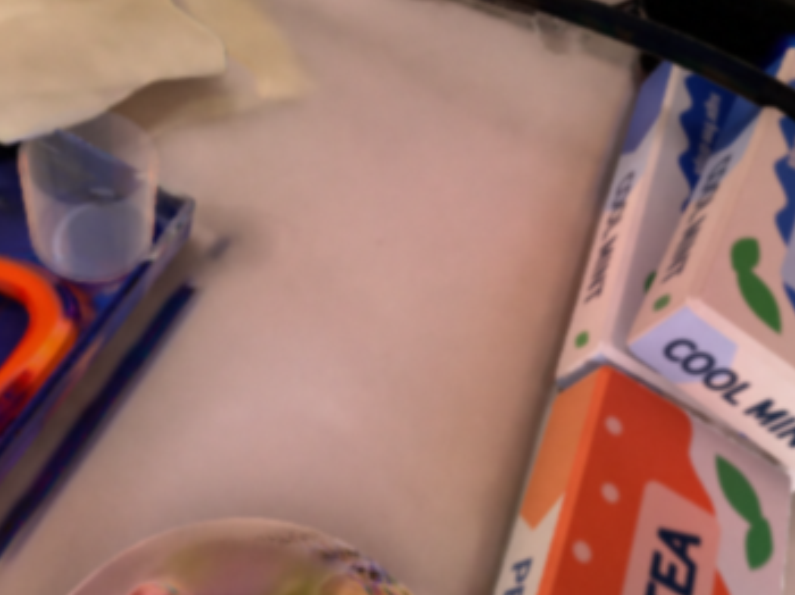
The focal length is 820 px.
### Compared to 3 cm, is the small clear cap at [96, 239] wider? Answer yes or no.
No.

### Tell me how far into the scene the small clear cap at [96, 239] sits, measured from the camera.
About 12.2 cm.

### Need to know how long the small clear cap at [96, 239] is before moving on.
About 2.7 cm.

